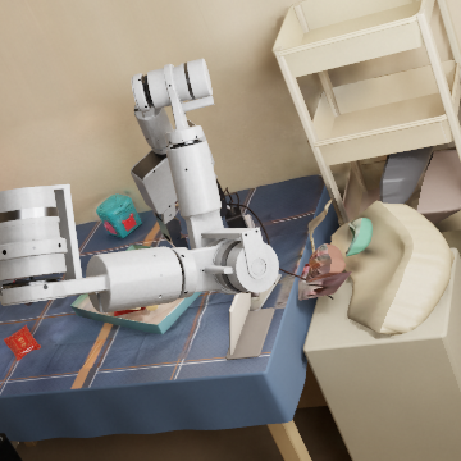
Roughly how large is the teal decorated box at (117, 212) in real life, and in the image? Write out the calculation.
Physical size ~ 10.9 cm
Edges: (108, 197), (130, 233)
Size in pixels = sqrt((130 - 108)**2 + (233 - 197)**2) = 42 px
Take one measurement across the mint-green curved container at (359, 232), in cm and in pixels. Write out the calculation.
Physical size ~ 7.5 cm
Edges: (358, 253), (361, 217)
Size in pixels = sqrt((361 - 358)**2 + (253 - 217)**2) = 36 px
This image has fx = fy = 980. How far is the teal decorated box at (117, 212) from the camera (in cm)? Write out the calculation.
Distance = focal length * physical size / size in pixels = 980 * 10.9 / 42 = 254.3 cm
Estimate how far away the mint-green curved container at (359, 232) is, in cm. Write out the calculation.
Distance = focal length * physical size / size in pixels = 980 * 7.5 / 36 = 204.2 cm
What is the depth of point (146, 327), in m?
2.068
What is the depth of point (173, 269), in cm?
156.3
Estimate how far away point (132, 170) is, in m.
1.822
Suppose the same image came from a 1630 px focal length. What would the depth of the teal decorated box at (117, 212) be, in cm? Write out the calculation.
Distance = focal length * physical size / size in pixels = 1630 * 10.9 / 42 = 423.0 cm
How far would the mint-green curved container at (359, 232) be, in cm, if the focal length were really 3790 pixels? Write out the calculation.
Distance = focal length * physical size / size in pixels = 3790 * 7.5 / 36 = 789.6 cm
